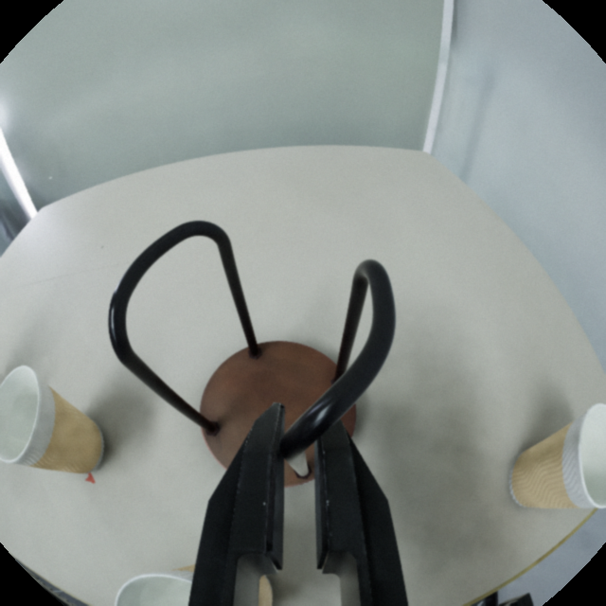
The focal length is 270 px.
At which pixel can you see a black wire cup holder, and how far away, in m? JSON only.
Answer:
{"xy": [259, 382], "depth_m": 0.175}

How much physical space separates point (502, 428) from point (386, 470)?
4.39 inches

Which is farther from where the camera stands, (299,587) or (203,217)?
(203,217)

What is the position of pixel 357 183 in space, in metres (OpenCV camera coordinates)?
(0.094, -0.207, 0.422)

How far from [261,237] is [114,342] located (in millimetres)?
269

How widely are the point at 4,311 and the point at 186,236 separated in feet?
1.649

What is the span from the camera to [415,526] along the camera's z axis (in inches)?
4.97

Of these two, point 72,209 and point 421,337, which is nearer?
point 421,337

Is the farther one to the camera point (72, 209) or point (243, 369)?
point (72, 209)

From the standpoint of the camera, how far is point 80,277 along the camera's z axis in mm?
288

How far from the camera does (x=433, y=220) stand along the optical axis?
0.352 metres

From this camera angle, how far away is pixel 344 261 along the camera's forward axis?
0.291 m

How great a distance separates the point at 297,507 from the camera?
14.2 centimetres

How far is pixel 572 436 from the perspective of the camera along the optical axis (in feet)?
0.286

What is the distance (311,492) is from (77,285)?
1.251ft

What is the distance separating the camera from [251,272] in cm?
28.2

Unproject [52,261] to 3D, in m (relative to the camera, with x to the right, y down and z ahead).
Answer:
(-0.447, -0.073, 0.321)

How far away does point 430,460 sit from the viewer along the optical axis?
15.7cm
